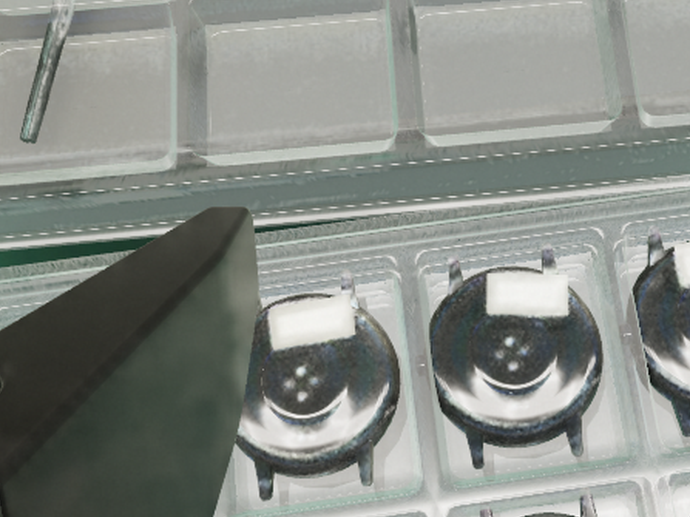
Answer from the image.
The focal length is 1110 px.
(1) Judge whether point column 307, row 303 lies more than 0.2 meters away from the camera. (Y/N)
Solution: Y
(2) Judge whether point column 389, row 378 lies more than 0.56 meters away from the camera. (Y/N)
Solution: N
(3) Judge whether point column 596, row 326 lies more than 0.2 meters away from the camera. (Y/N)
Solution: Y
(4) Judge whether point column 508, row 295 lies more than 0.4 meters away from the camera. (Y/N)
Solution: N
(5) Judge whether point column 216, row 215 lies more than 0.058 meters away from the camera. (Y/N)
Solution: Y
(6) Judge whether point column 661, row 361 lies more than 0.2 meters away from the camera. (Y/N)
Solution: Y
